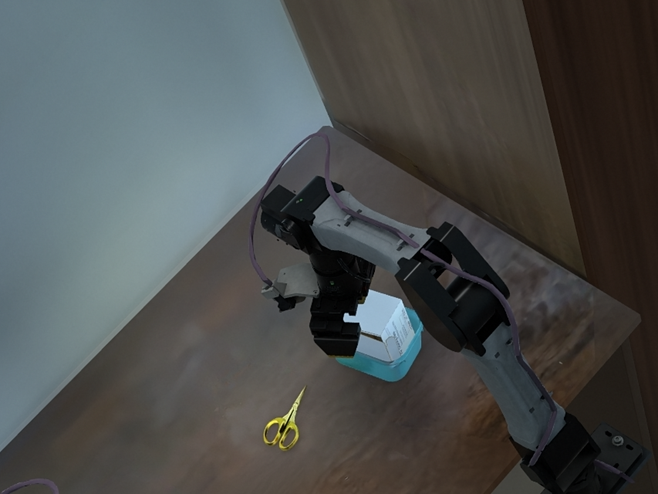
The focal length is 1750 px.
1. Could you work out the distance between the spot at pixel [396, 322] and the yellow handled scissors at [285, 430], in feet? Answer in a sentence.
The vector from the spot at pixel [396, 322] to the yellow handled scissors at [285, 430] has a length of 0.7 feet.
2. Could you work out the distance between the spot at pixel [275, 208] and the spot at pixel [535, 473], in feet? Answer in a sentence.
The vector from the spot at pixel [275, 208] to the spot at pixel [535, 473] has a length of 1.5 feet.
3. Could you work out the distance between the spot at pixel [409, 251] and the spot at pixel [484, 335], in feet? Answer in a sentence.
The vector from the spot at pixel [409, 251] to the spot at pixel [484, 335] has a length of 0.4 feet.
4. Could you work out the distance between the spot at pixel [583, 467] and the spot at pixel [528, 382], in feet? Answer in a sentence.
The vector from the spot at pixel [583, 467] to the spot at pixel [528, 382] has a length of 0.6 feet.
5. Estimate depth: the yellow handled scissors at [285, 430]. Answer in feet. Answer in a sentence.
Along the camera's viewing axis, the yellow handled scissors at [285, 430] is 8.0 feet out.
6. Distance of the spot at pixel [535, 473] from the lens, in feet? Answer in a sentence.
The spot at pixel [535, 473] sits 7.2 feet from the camera.
